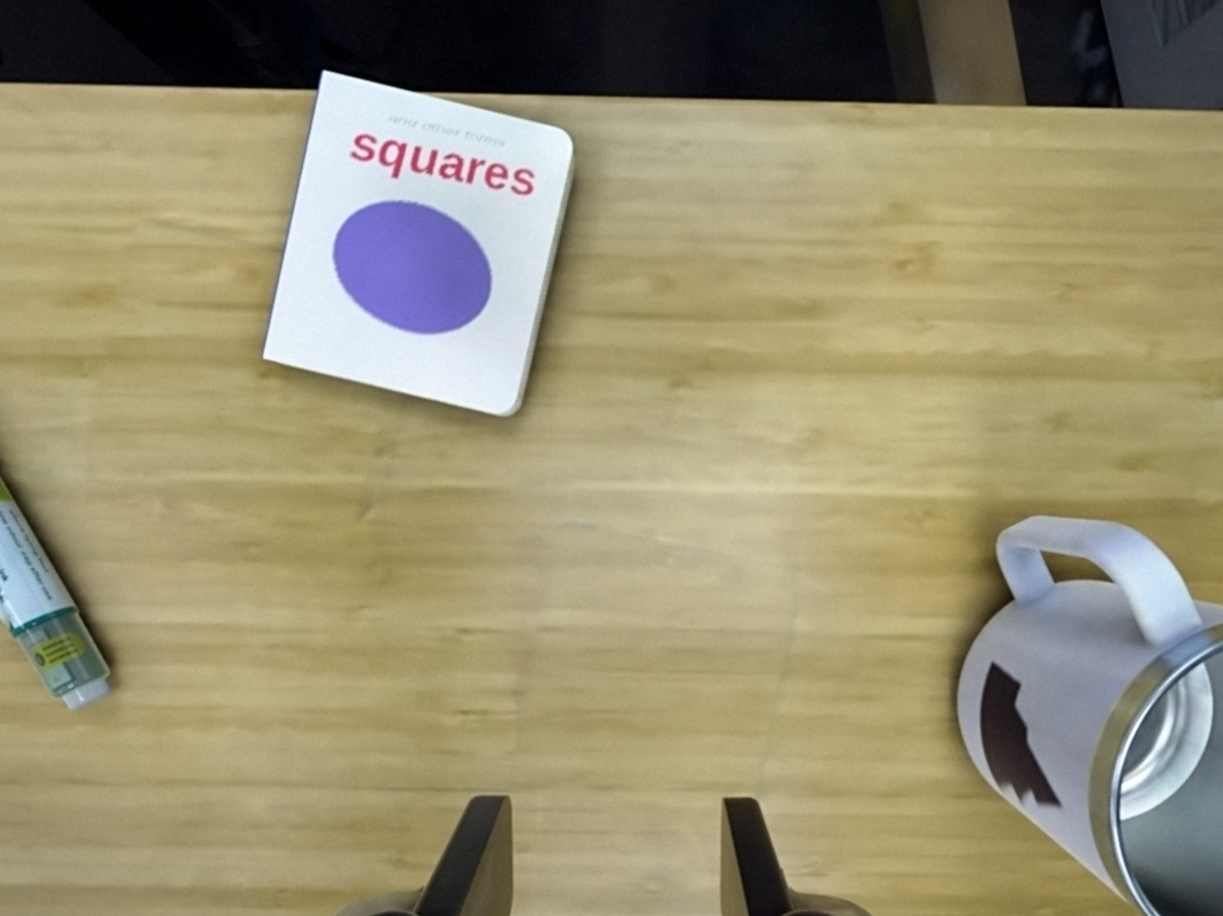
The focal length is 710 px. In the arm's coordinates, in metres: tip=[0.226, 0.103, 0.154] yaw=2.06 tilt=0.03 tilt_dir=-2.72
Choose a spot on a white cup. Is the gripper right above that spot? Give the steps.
White cup: pixel (1164, 814)
Spot straight below the gripper: (629, 663)
Offset right in the picture ≈ 0.183 m
Offset up in the picture ≈ -0.045 m
Picture right, in the arm's axes = (cos(yaw), sin(yaw)) = (cos(2.06), sin(2.06)) = (-0.470, 0.883)
Picture up, in the arm's axes = (-sin(yaw), cos(yaw)) = (-0.883, -0.470)
Move = offset right × picture right + offset up × picture up = 0.183 × (-0.470, 0.883) + (-0.045) × (-0.883, -0.470) = (-0.046, 0.183) m
New position = tip + move = (0.226, 0.103) + (-0.046, 0.183) = (0.180, 0.286) m
Distance to move = √((-0.046)² + 0.183²) = 0.189 m
Lined up (within 0.02 m)? 0.189 ≥ 0.02, so no
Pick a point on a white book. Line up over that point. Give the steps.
White book: pixel (410, 220)
Spot straight below the gripper: (629, 663)
Offset right in the picture ≈ -0.074 m
Offset up in the picture ≈ 0.157 m
Picture right, in the arm's axes = (cos(yaw), sin(yaw)) = (cos(2.06), sin(2.06)) = (-0.470, 0.883)
Picture up, in the arm's axes = (-sin(yaw), cos(yaw)) = (-0.883, -0.470)
Move = offset right × picture right + offset up × picture up = -0.074 × (-0.470, 0.883) + 0.157 × (-0.883, -0.470) = (-0.104, -0.139) m
New position = tip + move = (0.226, 0.103) + (-0.104, -0.139) = (0.122, -0.036) m
Distance to move = √((-0.104)² + (-0.139)²) = 0.174 m
Lined up to begin with (within 0.02 m)? 0.174 ≥ 0.02, so no
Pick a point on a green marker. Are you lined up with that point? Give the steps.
Green marker: pixel (63, 669)
Spot straight below the gripper: (629, 663)
Offset right in the picture ≈ -0.195 m
Offset up in the picture ≈ 0.003 m
Picture right, in the arm's axes = (cos(yaw), sin(yaw)) = (cos(2.06), sin(2.06)) = (-0.470, 0.883)
Picture up, in the arm's axes = (-sin(yaw), cos(yaw)) = (-0.883, -0.470)
Move = offset right × picture right + offset up × picture up = -0.195 × (-0.470, 0.883) + 0.003 × (-0.883, -0.470) = (0.089, -0.174) m
New position = tip + move = (0.226, 0.103) + (0.089, -0.174) = (0.315, -0.071) m
Distance to move = √(0.089² + (-0.174)²) = 0.195 m
Lined up (within 0.02 m)? 0.195 ≥ 0.02, so no
